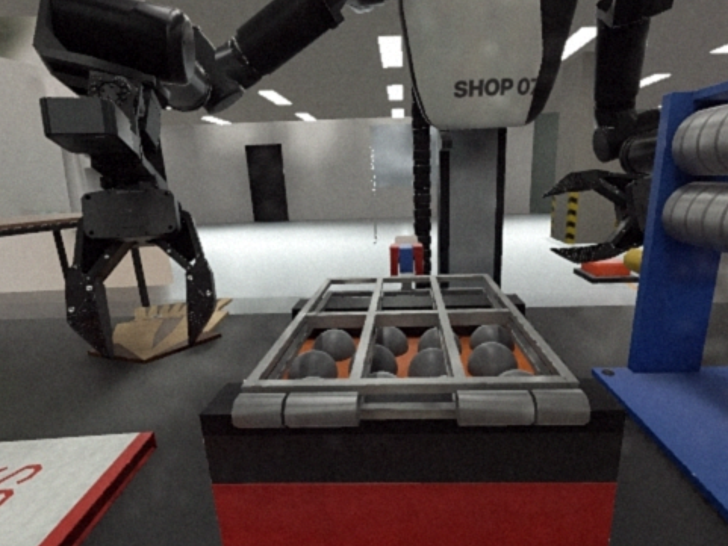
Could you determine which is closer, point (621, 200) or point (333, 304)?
point (333, 304)

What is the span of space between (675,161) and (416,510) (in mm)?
282

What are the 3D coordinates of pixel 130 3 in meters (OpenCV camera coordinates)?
(-0.233, -0.272, 0.411)

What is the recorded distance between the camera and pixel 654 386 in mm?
273

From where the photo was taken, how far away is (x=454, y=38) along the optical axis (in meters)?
0.61

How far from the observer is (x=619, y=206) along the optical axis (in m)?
0.54

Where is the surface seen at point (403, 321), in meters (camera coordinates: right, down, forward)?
(0.021, 0.025, 0.194)

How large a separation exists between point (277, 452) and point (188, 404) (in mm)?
209

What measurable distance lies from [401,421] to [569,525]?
7.7 cm

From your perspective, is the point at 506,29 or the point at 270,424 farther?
the point at 506,29

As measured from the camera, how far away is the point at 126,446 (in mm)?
251

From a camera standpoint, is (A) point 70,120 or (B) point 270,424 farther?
(A) point 70,120

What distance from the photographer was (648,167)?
25.57 inches

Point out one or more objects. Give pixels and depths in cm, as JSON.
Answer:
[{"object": "grill", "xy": [330, 403], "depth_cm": 12.2}]

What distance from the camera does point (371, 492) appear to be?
5.58 inches

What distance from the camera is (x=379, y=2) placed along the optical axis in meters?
0.66

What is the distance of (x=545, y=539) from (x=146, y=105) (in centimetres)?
49.1

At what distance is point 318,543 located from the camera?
0.493 ft
